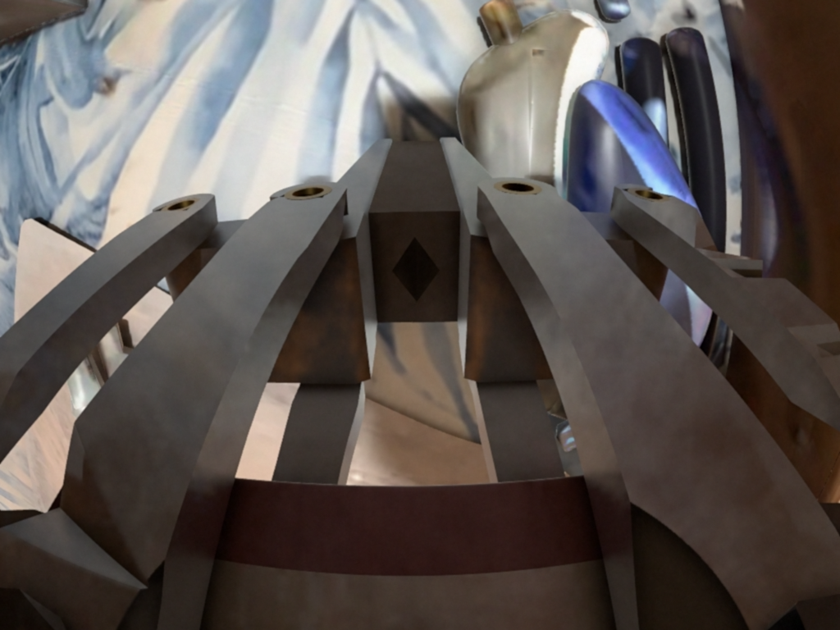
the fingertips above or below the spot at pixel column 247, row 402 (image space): Above.
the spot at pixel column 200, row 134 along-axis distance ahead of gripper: 1.4 cm.
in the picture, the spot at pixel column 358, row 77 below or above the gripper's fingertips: Above.
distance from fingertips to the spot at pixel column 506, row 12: 5.4 cm.
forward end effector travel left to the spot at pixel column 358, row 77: 1.6 cm.
